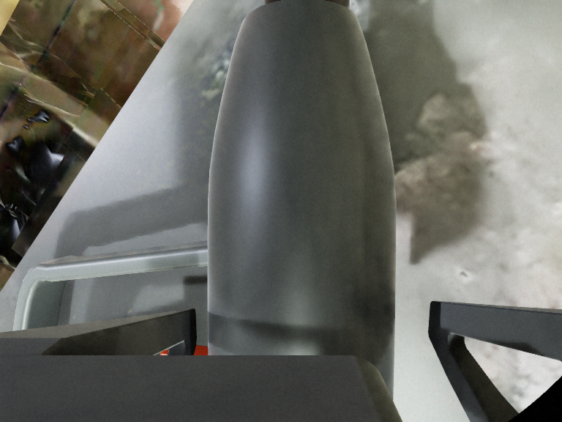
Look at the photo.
proximity winner the surface at [265, 40] vs the surface at [557, 341] = The surface at [557, 341].
the surface at [398, 349] range from camera = 6.4 inches.
the surface at [443, 237] distance from viewpoint = 6.0 inches.
depth to the surface at [321, 250] = 3.7 inches.
the surface at [170, 78] camera depth = 6.5 inches.
distance camera to the surface at [443, 343] = 4.7 inches.
